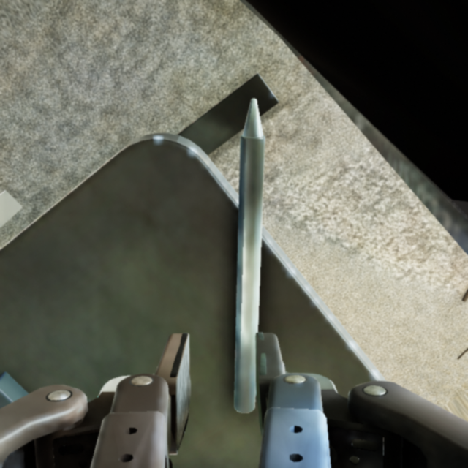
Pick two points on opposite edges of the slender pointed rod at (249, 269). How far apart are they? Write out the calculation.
Physical size ~ 14.2 cm
Edges: (246, 413), (253, 98)
Size in the image = sqrt((253 - 246)**2 + (413 - 98)**2) = 315 px
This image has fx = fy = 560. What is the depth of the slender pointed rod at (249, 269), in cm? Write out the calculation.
Distance from the camera = focal length * physical size / size in the image = 560 * 14.2 / 315 = 25.2 cm
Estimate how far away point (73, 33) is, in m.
0.995
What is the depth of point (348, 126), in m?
1.050
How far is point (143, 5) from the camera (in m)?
0.979
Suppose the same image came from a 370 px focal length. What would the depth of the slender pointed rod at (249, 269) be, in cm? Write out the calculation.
Distance from the camera = focal length * physical size / size in the image = 370 * 14.2 / 315 = 16.7 cm
